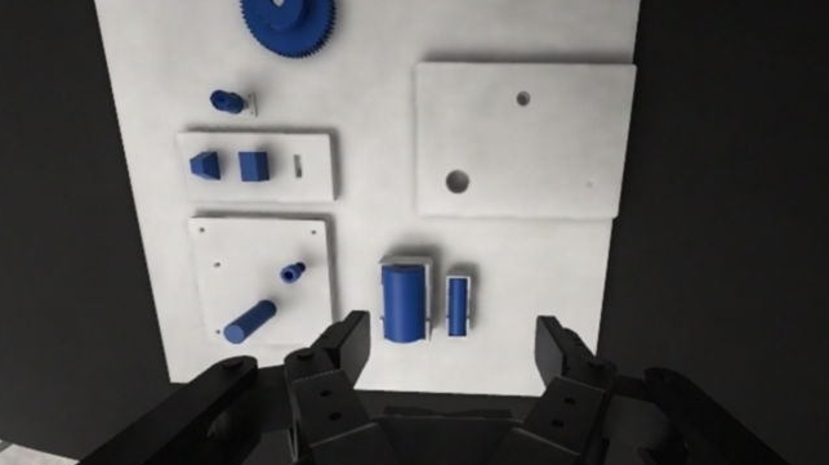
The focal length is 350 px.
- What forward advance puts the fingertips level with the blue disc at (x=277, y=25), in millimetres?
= 104
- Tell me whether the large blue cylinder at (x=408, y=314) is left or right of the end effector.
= left
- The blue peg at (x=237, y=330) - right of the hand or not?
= No.
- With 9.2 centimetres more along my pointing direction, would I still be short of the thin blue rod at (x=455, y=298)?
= Yes.
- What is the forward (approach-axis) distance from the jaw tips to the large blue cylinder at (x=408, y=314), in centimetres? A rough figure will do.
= 11
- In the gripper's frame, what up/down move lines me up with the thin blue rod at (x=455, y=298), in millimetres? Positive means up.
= -26
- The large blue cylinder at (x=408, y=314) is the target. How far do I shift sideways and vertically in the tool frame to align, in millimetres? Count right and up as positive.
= (-36, -34)
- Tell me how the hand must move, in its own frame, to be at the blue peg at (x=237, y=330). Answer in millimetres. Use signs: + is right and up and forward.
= (-157, -40, 91)
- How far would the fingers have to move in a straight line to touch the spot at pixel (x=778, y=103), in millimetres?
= 295
